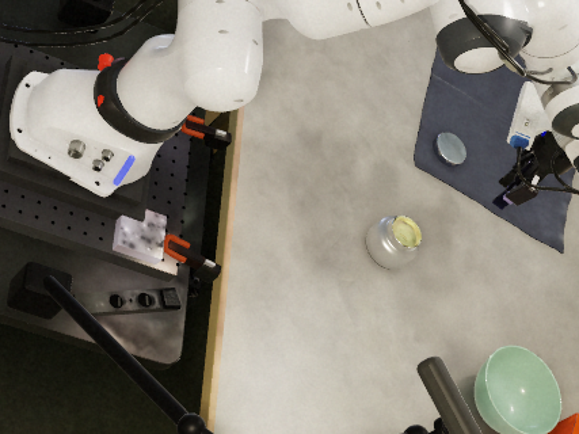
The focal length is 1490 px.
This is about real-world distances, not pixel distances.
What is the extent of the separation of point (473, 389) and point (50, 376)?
895 mm

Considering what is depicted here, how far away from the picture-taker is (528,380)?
95.42 inches

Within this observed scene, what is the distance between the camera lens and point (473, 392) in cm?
239.6

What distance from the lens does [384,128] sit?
2560 mm

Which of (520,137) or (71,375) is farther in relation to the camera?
(71,375)

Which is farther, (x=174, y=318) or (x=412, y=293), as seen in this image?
(x=412, y=293)

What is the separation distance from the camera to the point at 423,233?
2.496 metres

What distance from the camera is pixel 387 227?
2.389 meters

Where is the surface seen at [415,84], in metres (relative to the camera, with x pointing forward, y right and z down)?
(2.651, 0.224, -0.234)

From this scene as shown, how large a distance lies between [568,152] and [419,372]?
67.0 centimetres

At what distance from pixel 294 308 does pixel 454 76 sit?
65.5 centimetres

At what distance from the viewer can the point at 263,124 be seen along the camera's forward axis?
7.928ft

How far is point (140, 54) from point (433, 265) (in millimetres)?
708

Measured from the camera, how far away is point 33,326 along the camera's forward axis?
2.059 metres

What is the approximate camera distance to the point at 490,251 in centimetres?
256.1

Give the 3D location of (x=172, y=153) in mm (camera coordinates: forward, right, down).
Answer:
(2286, -179, -97)

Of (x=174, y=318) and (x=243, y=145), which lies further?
(x=243, y=145)
